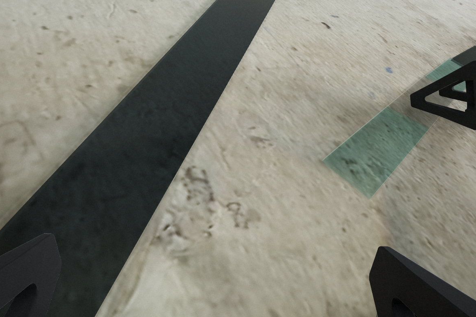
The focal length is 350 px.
tool tip to the spot at pixel (32, 1) = 35.8 cm.
hand lateral shift for the spot at pixel (463, 210) = Right: 21.1 cm.
the spot at pixel (438, 185) L/R of the jaws = Right.
